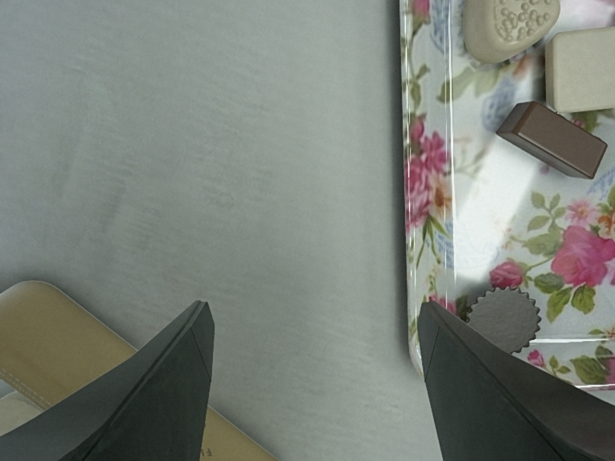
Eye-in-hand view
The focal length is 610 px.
The depth of the brown bar chocolate seen at (x=530, y=124) is 21 cm.
The direct distance between the brown bar chocolate seen at (x=530, y=124) and the surface at (x=454, y=76) works out to 3 cm.
The surface at (x=454, y=76) sits 23 cm from the camera.
Out of the surface at (x=213, y=421) and the surface at (x=167, y=347), closest to the camera is the surface at (x=167, y=347).
distance from the surface at (x=167, y=347) to the surface at (x=518, y=460) is roughly 6 cm
The distance from the camera to the surface at (x=512, y=139) comes out to 22 cm.
The range from the camera to the surface at (x=559, y=192) is 24 cm.
The surface at (x=438, y=148) lies at roughly 23 cm from the camera.
